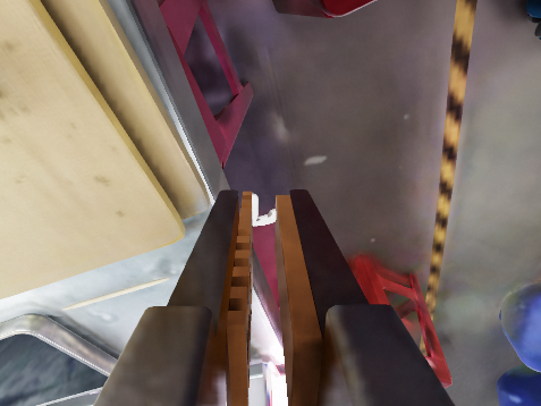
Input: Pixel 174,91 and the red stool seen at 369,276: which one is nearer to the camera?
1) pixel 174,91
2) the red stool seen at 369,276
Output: 1)
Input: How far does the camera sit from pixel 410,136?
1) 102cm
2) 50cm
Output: 1)
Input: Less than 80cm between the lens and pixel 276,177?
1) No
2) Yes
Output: 1)
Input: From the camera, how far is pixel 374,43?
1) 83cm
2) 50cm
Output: 1)
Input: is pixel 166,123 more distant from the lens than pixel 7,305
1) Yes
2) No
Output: 2)
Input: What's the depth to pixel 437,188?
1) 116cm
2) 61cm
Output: 1)
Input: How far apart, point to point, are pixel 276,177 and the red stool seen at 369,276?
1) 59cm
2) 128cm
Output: 1)
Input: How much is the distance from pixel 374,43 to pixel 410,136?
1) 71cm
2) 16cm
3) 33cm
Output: 3)
